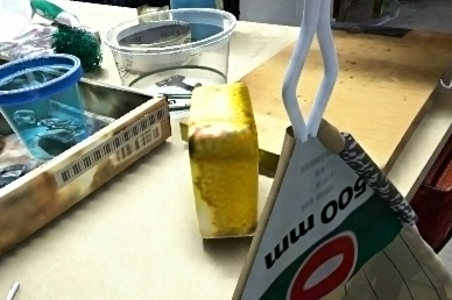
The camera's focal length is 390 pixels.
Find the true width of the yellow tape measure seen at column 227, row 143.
Just about 3.2 centimetres.
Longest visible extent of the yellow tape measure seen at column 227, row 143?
8.4 centimetres, roughly.
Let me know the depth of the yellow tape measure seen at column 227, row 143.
The depth is 17.8 centimetres.
